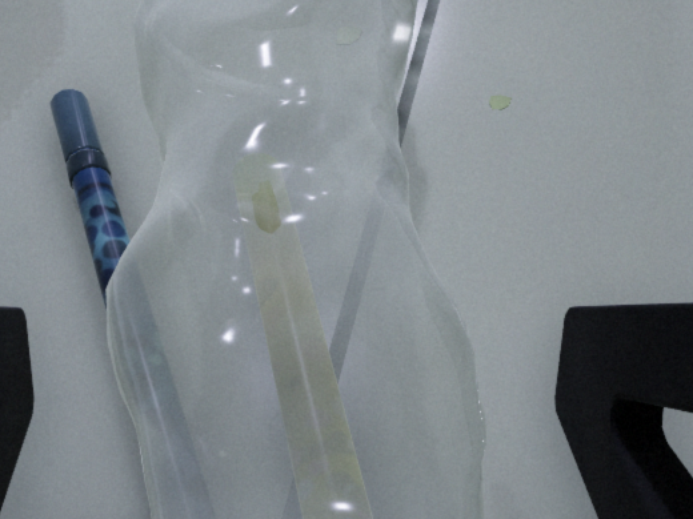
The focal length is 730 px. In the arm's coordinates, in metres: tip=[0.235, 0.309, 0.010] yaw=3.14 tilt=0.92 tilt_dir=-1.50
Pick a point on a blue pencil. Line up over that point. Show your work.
Blue pencil: at (105, 253)
Going straight down, the gripper lands at: (302, 403)
Gap right in the image ≈ -0.037 m
Gap up in the image ≈ 0.035 m
Image right, in the arm's axes = (cos(yaw), sin(yaw)) = (cos(3.14), sin(3.14)) = (-1.000, 0.002)
Image up, in the arm's axes = (-sin(yaw), cos(yaw)) = (-0.002, -1.000)
Move = gap right * image right + gap up * image up = -0.037 * (-1.000, 0.002) + 0.035 * (-0.002, -1.000) = (0.037, -0.035) m
Target = tip + move = (0.235, 0.309) + (0.037, -0.035) = (0.272, 0.274) m
Length of the move = sqrt(0.037^2 + (-0.035)^2) = 0.051 m
Lined up before the move (within 0.02 m)? 0.051 >= 0.02, so no
